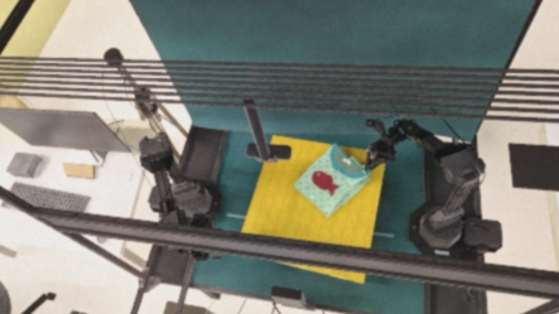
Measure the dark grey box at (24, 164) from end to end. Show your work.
True size ≈ 13.3 cm
Edge pixels: (12, 158), (37, 171)
Size in pixels = √((37 - 12)² + (171 - 158)²) = 28 px
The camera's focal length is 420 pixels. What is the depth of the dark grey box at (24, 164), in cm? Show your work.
Distance = focal length × true size / size in pixels = 420 × 13.3 / 28 = 199.5 cm
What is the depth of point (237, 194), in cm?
172.7
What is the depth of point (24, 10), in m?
0.952
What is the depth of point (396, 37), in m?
1.338
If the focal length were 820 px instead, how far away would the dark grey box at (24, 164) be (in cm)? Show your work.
Distance = focal length × true size / size in pixels = 820 × 13.3 / 28 = 389.5 cm
